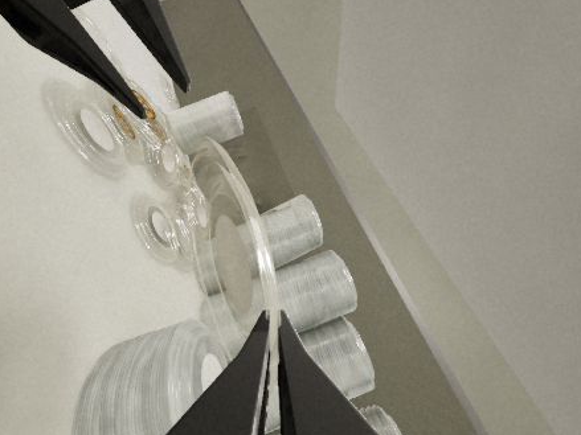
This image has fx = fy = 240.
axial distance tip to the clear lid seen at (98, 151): 307mm
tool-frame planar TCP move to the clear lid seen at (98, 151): left 272mm; up 38mm
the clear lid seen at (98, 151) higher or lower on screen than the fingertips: higher
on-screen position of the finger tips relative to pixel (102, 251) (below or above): below
